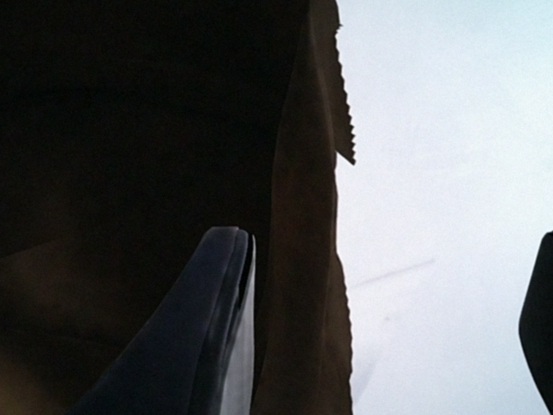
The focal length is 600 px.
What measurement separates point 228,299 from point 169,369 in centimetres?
1.3

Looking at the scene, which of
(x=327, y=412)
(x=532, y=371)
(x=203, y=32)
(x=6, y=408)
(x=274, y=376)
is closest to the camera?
(x=532, y=371)

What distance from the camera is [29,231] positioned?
1.248 ft

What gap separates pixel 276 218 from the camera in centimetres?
21.9

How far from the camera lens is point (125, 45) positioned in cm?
33.4

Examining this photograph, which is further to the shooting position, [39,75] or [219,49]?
[39,75]

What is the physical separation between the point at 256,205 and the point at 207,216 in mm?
32

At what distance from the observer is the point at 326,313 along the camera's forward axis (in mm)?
130

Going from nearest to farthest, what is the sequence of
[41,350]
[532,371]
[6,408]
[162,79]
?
[532,371] < [6,408] < [41,350] < [162,79]

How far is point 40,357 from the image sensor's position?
260 millimetres

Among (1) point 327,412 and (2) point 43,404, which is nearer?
(1) point 327,412

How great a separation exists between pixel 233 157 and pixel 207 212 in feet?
0.133

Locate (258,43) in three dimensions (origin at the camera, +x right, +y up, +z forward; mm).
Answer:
(-8, 78, 288)

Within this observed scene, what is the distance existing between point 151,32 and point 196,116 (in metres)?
0.091

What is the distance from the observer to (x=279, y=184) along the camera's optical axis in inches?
8.56

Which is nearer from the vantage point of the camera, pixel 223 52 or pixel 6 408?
pixel 6 408

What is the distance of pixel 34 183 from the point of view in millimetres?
388

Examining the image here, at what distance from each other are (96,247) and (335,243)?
0.945ft

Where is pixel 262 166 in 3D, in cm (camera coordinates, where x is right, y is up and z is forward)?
(-0.9, 2.7, 39.8)

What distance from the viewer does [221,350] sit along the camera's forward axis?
0.061 metres

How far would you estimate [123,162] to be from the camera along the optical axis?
39.4 centimetres

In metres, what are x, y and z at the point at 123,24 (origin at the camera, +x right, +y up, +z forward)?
(-0.080, 0.096, 0.316)

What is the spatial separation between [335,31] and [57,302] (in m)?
0.299
